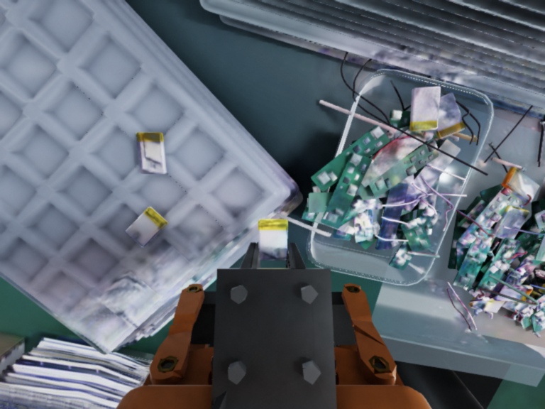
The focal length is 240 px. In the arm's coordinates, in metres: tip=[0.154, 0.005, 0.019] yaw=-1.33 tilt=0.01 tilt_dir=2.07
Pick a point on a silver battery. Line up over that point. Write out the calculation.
Silver battery: at (155, 155)
Where the gripper would land: (273, 226)
Error right in the picture ≈ -0.094 m
Error up in the picture ≈ 0.077 m
Picture right, in the arm's axes = (cos(yaw), sin(yaw)) = (cos(-1.33), sin(-1.33)) = (0.238, -0.971)
Picture up, in the arm's axes = (-sin(yaw), cos(yaw)) = (0.971, 0.238)
Move = error right × picture right + error up × picture up = -0.094 × (0.238, -0.971) + 0.077 × (0.971, 0.238) = (0.052, 0.110) m
Goal = tip + move = (0.154, 0.005) + (0.052, 0.110) = (0.206, 0.115) m
Distance to move = √(0.052² + 0.110²) = 0.122 m
Lined up before the move (within 0.02 m)? 0.122 ≥ 0.02, so no
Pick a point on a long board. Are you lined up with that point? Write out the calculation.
Long board: at (353, 173)
Where the gripper would land: (273, 226)
Error right in the picture ≈ 0.066 m
Error up in the picture ≈ 0.061 m
Picture right, in the arm's axes = (cos(yaw), sin(yaw)) = (cos(-1.33), sin(-1.33)) = (0.238, -0.971)
Picture up, in the arm's axes = (-sin(yaw), cos(yaw)) = (0.971, 0.238)
Move = error right × picture right + error up × picture up = 0.066 × (0.238, -0.971) + 0.061 × (0.971, 0.238) = (0.075, -0.050) m
Goal = tip + move = (0.154, 0.005) + (0.075, -0.050) = (0.229, -0.045) m
Distance to move = √(0.075² + (-0.050)²) = 0.090 m
Lined up (within 0.02 m)? 0.090 ≥ 0.02, so no
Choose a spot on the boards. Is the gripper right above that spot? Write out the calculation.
Boards: at (416, 183)
Where the gripper would land: (273, 226)
Error right in the picture ≈ 0.129 m
Error up in the picture ≈ 0.051 m
Picture right, in the arm's axes = (cos(yaw), sin(yaw)) = (cos(-1.33), sin(-1.33)) = (0.238, -0.971)
Picture up, in the arm's axes = (-sin(yaw), cos(yaw)) = (0.971, 0.238)
Move = error right × picture right + error up × picture up = 0.129 × (0.238, -0.971) + 0.051 × (0.971, 0.238) = (0.080, -0.113) m
Goal = tip + move = (0.154, 0.005) + (0.080, -0.113) = (0.234, -0.108) m
Distance to move = √(0.080² + (-0.113)²) = 0.138 m
Lined up (within 0.02 m)? 0.138 ≥ 0.02, so no
